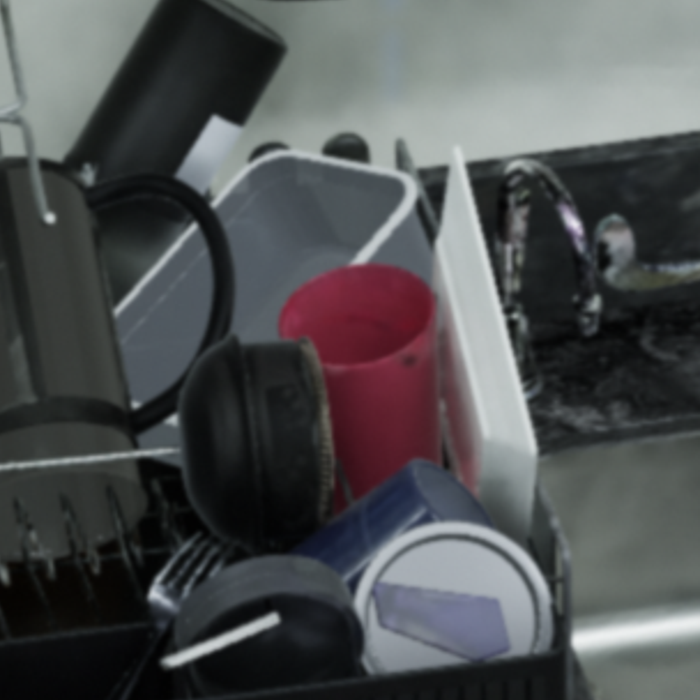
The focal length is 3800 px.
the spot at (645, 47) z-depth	2.14 m
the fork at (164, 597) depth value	1.70 m
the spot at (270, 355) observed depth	1.78 m
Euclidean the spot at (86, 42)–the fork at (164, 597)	0.46 m
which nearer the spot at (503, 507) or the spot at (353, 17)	the spot at (503, 507)
